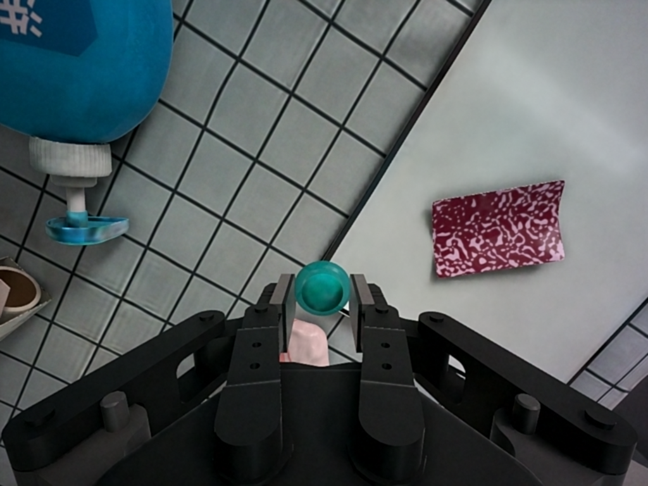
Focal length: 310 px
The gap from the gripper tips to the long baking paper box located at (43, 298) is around 225 millimeters.
